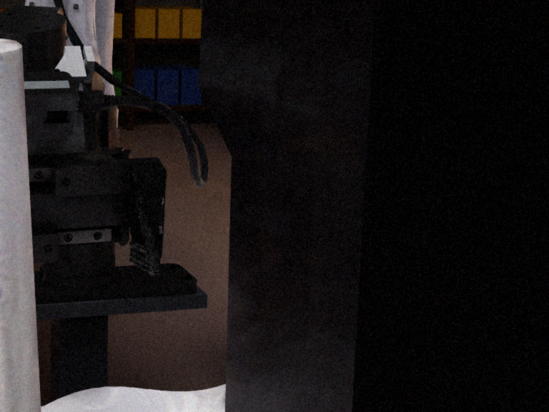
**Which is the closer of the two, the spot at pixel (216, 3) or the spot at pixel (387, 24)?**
the spot at pixel (387, 24)

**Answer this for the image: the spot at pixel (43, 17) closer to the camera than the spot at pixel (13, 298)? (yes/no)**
no

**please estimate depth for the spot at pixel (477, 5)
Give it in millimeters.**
497mm

